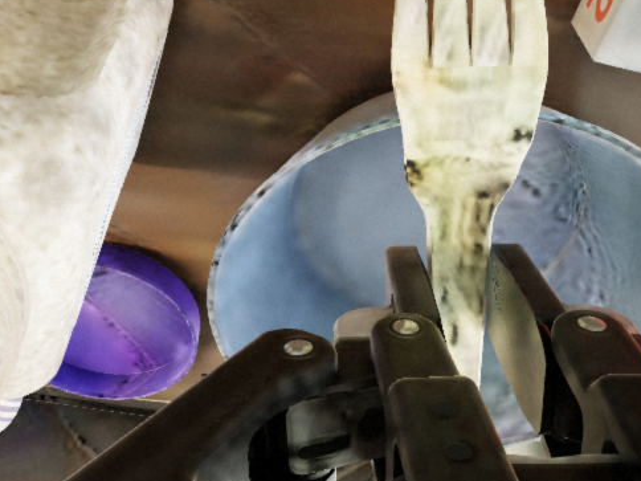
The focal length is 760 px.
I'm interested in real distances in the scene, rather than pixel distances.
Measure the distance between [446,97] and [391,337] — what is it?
46 millimetres

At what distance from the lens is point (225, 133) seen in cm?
29.5

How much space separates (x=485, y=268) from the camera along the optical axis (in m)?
0.164

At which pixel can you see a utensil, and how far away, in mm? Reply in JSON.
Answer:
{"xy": [480, 104], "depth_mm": 138}

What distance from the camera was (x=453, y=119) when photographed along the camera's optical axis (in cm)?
13.9

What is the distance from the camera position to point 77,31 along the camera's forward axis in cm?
20.8

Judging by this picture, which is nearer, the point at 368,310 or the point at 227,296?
the point at 368,310

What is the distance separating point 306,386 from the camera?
11.4cm

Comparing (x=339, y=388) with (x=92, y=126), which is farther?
(x=92, y=126)

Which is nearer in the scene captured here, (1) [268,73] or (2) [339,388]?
(2) [339,388]

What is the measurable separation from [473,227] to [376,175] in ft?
0.477

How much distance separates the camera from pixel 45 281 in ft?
0.572

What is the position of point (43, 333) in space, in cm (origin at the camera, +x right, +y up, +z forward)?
(-6.9, -2.3, 18.7)

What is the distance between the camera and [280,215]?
30.3cm

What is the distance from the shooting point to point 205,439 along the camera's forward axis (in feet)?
0.322

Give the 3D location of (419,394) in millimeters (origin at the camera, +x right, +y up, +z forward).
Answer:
(13, -20, 99)

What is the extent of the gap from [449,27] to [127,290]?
9.79 inches

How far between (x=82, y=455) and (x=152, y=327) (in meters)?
1.156
